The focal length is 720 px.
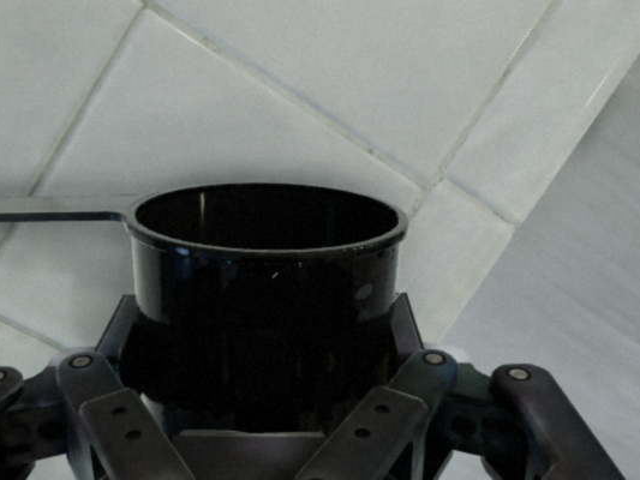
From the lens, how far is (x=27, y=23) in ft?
0.699

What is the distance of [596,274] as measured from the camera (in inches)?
52.64

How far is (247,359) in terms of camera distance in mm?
170

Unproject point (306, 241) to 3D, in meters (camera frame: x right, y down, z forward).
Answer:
(-0.004, 0.001, 0.234)

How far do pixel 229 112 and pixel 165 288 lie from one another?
7.9 cm

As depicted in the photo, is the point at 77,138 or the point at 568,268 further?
the point at 568,268

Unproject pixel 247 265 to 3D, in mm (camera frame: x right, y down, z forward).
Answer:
(-16, 6, 163)

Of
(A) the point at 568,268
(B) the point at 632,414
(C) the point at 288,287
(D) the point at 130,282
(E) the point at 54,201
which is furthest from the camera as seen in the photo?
(B) the point at 632,414

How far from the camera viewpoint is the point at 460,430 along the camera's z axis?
16.9 cm

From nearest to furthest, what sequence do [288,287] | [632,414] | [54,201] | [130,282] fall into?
[288,287] < [54,201] < [130,282] < [632,414]

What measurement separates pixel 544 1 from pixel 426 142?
0.200 ft

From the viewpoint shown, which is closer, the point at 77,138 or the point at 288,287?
the point at 288,287

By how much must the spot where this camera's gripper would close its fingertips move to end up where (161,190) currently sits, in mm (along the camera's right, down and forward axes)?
(-36, -38, 11)

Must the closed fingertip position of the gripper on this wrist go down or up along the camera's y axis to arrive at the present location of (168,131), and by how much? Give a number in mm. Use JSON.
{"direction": "up", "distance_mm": 57}

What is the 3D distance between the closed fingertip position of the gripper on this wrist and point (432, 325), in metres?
0.070

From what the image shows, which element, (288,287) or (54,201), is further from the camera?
(54,201)

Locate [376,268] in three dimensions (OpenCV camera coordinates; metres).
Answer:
(0.014, 0.007, 0.177)

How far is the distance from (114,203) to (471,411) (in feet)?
0.360

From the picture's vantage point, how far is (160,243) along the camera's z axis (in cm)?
16.7

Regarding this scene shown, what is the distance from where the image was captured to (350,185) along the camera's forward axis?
246 millimetres

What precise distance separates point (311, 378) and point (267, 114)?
97mm

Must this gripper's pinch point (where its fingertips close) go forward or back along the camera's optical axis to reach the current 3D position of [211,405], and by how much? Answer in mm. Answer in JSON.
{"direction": "back", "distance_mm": 47}

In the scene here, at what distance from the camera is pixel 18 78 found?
21.6 cm

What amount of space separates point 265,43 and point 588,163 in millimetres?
1162

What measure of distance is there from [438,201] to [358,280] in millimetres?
89

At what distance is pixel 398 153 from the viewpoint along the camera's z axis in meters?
0.247

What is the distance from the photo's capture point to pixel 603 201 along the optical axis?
1303 millimetres
